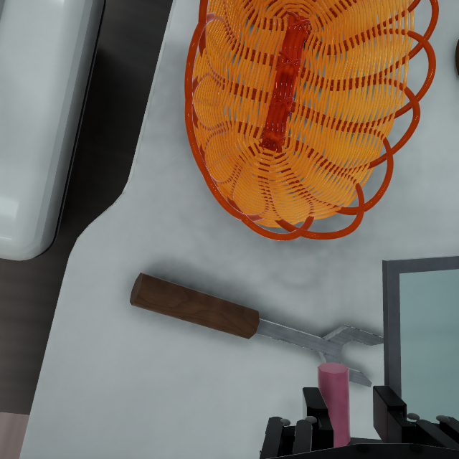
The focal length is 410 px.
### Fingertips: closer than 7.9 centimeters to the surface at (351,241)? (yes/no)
No

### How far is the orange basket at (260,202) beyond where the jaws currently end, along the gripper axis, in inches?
1.7 inches

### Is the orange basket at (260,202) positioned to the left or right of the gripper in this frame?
Left

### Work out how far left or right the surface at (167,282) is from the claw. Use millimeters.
Left: 83 millimeters

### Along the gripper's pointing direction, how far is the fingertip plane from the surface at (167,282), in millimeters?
29 millimeters

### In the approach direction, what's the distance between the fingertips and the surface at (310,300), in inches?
2.9 inches

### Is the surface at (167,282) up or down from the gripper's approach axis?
Up

